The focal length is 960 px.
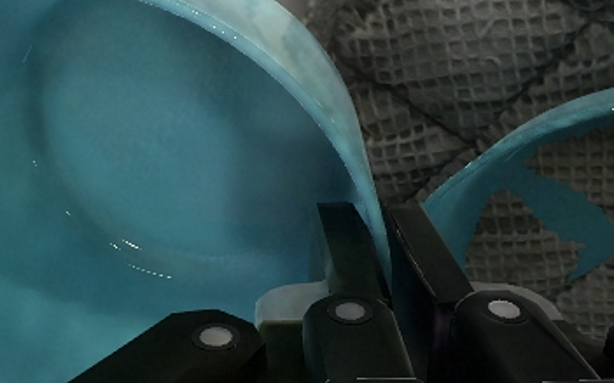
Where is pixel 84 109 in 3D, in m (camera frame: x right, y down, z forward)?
(-0.048, -0.018, 0.205)

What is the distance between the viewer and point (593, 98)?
0.227 meters

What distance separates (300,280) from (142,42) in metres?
0.060

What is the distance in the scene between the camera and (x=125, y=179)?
8.35 inches

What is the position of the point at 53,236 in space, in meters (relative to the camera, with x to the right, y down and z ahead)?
(-0.058, 0.010, 0.213)

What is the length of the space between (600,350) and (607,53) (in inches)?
5.06

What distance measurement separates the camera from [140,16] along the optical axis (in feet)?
0.624

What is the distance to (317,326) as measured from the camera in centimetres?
12.3

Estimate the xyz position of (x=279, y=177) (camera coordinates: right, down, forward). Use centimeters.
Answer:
(-0.6, -0.3, 20.3)

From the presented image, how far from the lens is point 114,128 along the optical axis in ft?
0.675

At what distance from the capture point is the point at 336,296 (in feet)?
0.429

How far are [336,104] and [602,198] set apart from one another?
0.135m

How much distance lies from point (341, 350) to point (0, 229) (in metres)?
0.112

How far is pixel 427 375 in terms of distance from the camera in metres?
0.141

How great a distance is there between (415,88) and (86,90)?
9.3 cm

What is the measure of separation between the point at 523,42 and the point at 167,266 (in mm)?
103

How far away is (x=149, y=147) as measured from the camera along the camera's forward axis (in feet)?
0.677

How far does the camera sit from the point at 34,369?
7.77 inches
